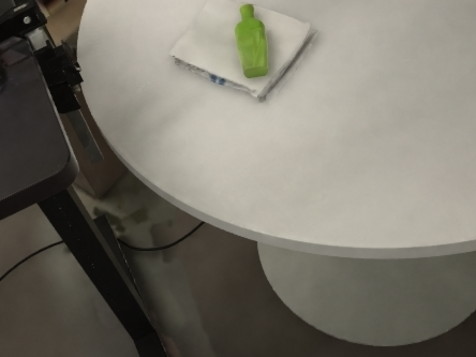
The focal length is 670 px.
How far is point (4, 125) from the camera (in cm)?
66.2
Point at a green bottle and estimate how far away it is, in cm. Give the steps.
Pixel: (254, 65)
Endpoints: (235, 43), (266, 38)
Size in pixels = √((266 - 235)² + (43 - 38)²) = 31 px
Physical size ≈ 4.3 cm
Distance = focal length · physical size / size in pixels = 670 · 4.3 / 31 = 92.9 cm
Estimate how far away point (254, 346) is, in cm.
144.1
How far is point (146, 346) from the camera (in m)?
1.392
